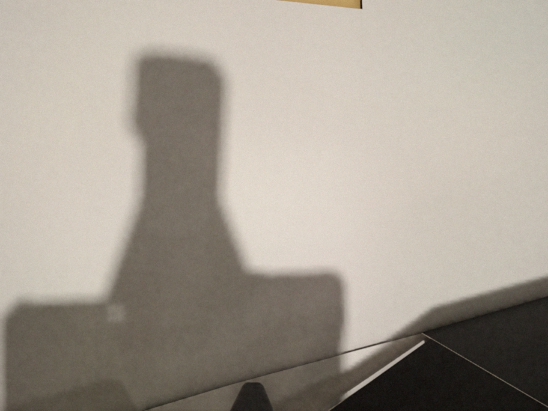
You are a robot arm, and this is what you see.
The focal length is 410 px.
Of point <347, 154> and point <22, 265>, which is a longer way from the camera? Answer: point <347, 154>
I want to know how far point <87, 150> is from the camera. Answer: about 126 millimetres
How much distance lies between point <174, 36> and point <236, 358>, point to point? Answer: about 108 millimetres
Which one is closer to the lens, point <174, 36> or point <423, 49>, in this image? Answer: point <174, 36>
